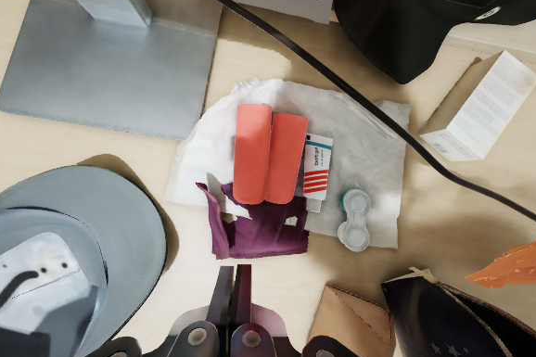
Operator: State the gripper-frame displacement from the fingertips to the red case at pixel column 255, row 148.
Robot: Right 0.5 inches, then up 3.3 inches, then forward 3.7 inches.
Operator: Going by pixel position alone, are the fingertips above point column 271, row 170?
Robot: No.
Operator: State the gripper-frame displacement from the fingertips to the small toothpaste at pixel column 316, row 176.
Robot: Right 3.2 inches, then up 2.1 inches, then forward 3.8 inches.
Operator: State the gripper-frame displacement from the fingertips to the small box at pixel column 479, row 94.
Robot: Right 10.5 inches, then up 5.7 inches, then forward 3.6 inches.
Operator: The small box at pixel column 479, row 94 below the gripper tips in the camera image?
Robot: No.
